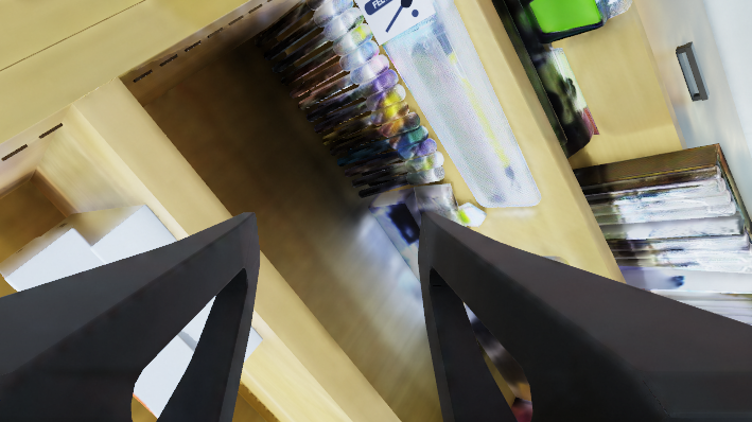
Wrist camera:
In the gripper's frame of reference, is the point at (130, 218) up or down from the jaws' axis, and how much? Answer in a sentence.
It's 6.3 cm down in the gripper's frame.
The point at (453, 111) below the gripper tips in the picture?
No.
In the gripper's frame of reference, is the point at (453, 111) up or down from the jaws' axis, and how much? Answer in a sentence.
The gripper should go 10.0 cm down.
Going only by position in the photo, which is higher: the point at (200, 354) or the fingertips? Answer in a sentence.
The fingertips are higher in the photo.
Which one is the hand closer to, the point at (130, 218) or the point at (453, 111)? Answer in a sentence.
Closest is the point at (130, 218).
